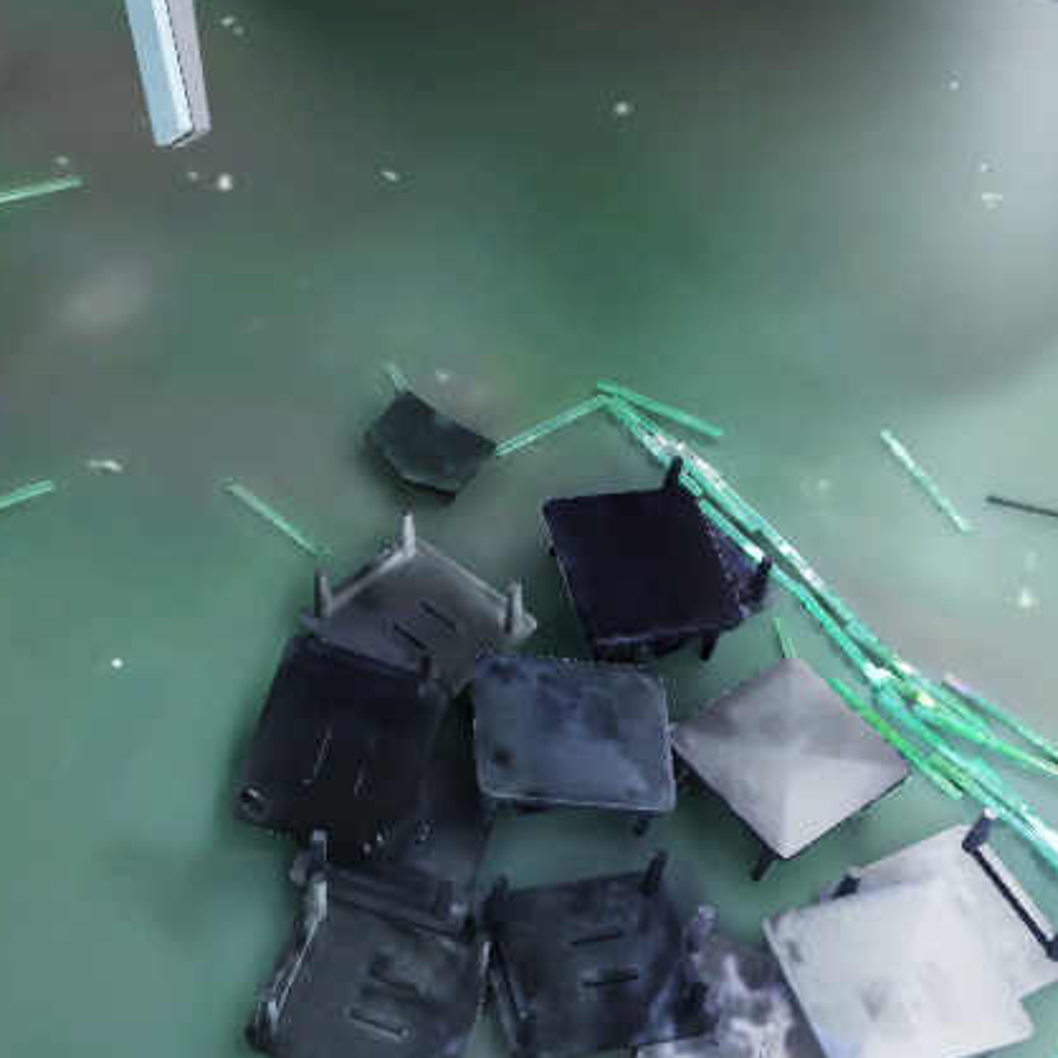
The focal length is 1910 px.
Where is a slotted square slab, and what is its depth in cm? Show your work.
Pixel: (322, 1016)
Edges: (275, 959), (470, 1030)
Size in pixels = √((470 − 275)² + (1030 − 959)²) = 208 px
Actual size ≈ 4.4 cm
Depth = focal length × actual size ÷ size in pixels = 1910 × 4.4 ÷ 208 = 40.4 cm
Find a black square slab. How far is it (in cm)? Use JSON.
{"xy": [659, 563], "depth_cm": 46.2}
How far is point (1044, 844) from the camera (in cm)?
43.4
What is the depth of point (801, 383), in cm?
53.4
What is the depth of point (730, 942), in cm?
41.6
